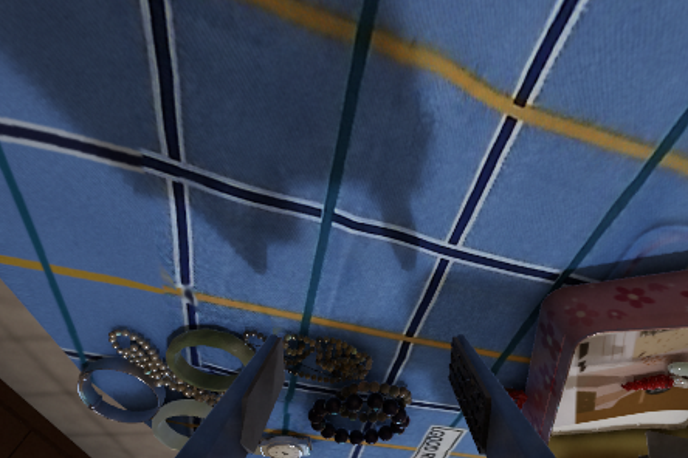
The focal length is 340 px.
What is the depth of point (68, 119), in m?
0.158
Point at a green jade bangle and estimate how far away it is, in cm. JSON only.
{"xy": [174, 348], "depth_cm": 23.8}
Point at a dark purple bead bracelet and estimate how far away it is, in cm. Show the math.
Position in the image: (355, 435)
Edge pixels: (311, 423), (407, 414)
Span in the image = √((407 − 311)² + (423 − 414)²) = 96 px
Real span ≈ 8.5 cm
Depth = focal length × real span / span in the image = 340 × 8.5 / 96 = 30.1 cm
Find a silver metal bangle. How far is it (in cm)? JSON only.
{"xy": [121, 416], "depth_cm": 29.9}
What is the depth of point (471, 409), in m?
0.134
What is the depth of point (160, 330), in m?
0.244
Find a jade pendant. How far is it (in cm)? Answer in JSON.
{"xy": [660, 382], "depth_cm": 26.6}
